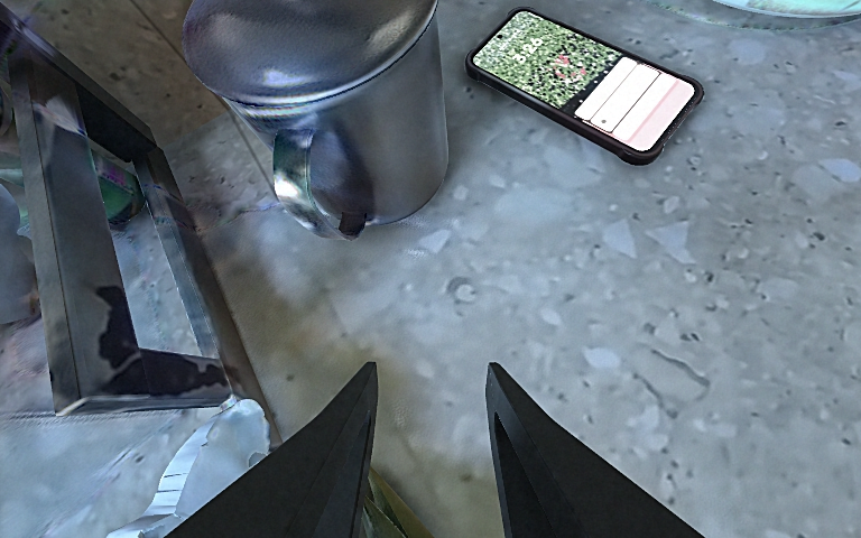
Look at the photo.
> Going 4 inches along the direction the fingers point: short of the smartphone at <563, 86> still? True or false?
True.
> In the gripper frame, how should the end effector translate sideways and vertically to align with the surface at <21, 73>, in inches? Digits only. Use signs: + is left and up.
(+8.7, +3.7)
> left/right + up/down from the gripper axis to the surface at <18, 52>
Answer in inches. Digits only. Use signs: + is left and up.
(+9.1, +4.1)
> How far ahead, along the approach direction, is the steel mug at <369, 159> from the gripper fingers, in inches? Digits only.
4.0
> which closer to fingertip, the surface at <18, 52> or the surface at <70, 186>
surface at <70, 186>
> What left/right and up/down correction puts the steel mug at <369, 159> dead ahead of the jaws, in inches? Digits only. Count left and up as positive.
(+1.3, +2.1)
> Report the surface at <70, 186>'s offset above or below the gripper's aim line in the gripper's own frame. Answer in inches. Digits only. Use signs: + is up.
+1.7
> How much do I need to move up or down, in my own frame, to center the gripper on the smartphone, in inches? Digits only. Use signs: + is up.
+3.5
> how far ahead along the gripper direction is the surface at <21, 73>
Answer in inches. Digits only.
5.0
